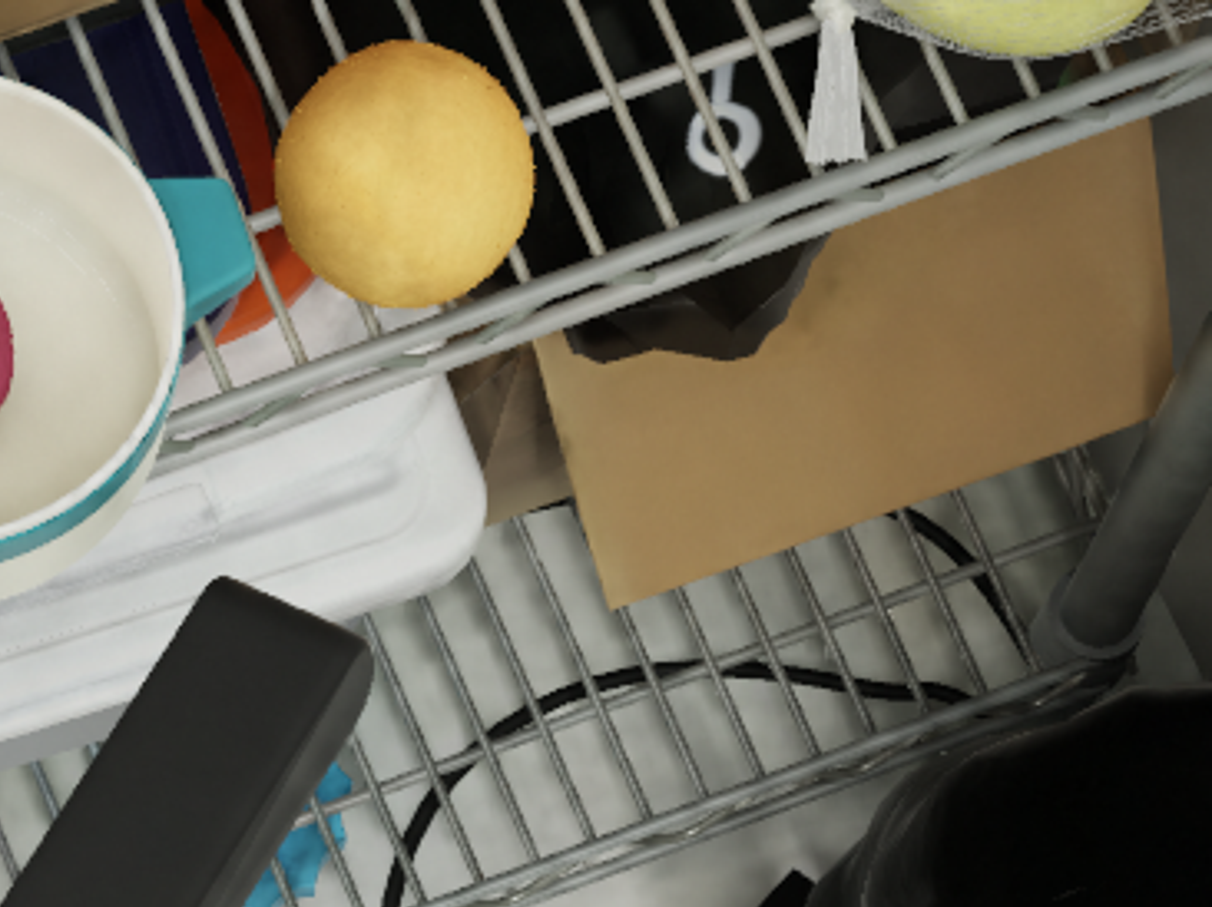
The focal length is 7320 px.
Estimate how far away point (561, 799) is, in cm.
256.1
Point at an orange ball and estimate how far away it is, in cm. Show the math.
Location: (352, 196)
Opposite edges: (333, 284), (478, 66)
Apparent size = √((478 - 333)² + (284 - 66)²) = 262 px
Physical size ≈ 6.4 cm
Depth = focal length · physical size / apparent size = 7320 · 6.4 / 262 = 178.8 cm
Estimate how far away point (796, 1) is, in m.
2.218
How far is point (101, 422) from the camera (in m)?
1.808
